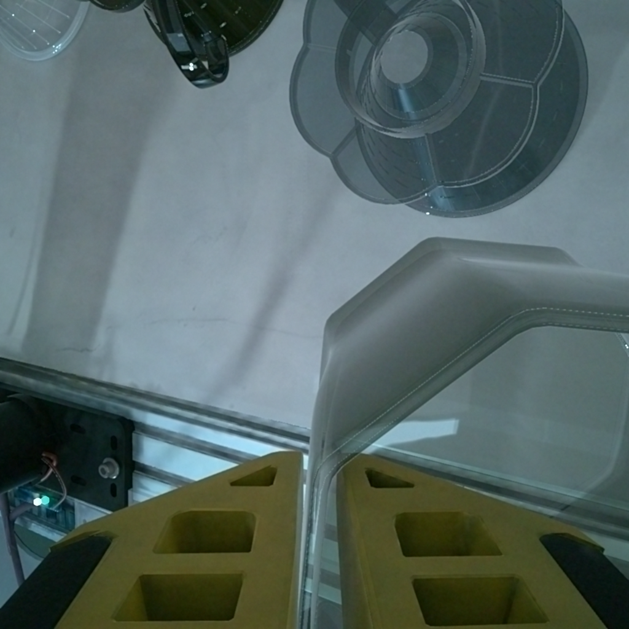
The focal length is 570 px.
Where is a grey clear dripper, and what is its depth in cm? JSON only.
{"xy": [454, 140], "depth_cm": 20.0}
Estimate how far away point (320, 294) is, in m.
0.32
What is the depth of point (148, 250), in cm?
37.1
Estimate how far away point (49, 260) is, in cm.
41.6
